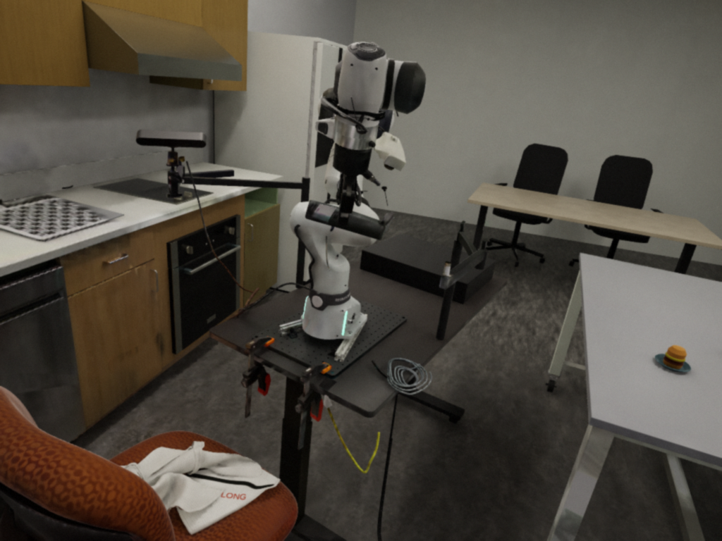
Estimate the camera's range to the white cloth at (214, 486).
That's 1.23m.
Distance of the coiled cord at (415, 375) from the lens?
It's about 1.33m away.
What's the as-the-crow-flies distance from the wooden drawer at (139, 248) to the spot at (127, 446)?
About 0.83m, straight-line.
Please tell me the depth of the spot at (520, 489) as seen from the camera.
1.97m, roughly.
How much distance lies between the spot at (498, 461) and the cupboard door at (257, 225), point to point?
Best guess: 1.88m.
Which is nearer to us in this shot, the spot at (316, 225) or the cupboard door at (257, 225)?
Going with the spot at (316, 225).
